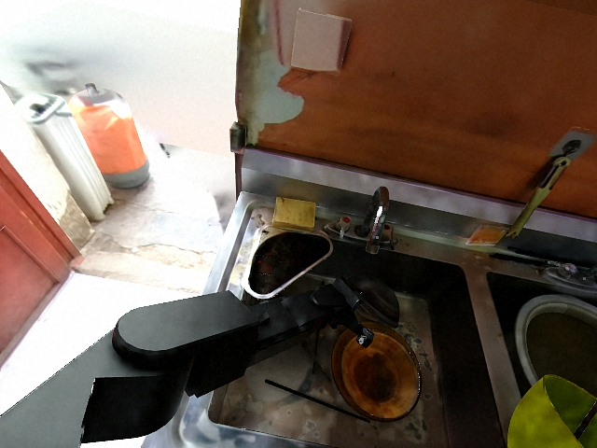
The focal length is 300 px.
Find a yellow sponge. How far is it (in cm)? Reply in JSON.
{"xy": [299, 218], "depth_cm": 70.9}
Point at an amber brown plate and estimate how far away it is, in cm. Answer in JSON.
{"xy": [373, 383], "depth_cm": 66.6}
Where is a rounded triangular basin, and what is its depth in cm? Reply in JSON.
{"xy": [261, 236], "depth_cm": 69.0}
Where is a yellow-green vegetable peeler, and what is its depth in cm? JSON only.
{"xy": [531, 207], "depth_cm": 65.6}
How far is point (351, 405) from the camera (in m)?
0.606
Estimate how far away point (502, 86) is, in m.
0.522
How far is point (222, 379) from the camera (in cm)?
39.0
